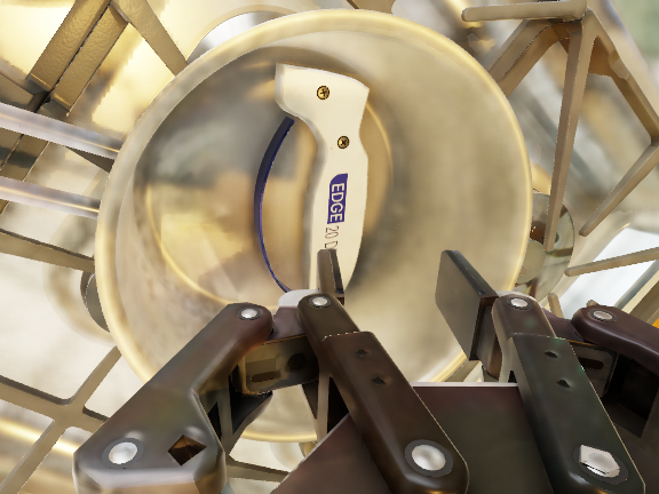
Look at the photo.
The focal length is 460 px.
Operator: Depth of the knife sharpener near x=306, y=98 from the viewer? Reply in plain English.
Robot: Roughly 230 millimeters from the viewpoint.
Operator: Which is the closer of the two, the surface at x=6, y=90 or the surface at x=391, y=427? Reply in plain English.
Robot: The surface at x=391, y=427 is closer.
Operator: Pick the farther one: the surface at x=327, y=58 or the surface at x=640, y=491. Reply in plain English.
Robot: The surface at x=327, y=58 is further away.
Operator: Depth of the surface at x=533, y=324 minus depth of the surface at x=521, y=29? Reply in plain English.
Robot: My estimate is -200 millimeters.
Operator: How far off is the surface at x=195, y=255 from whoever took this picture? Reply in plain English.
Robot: Close to 256 millimeters.
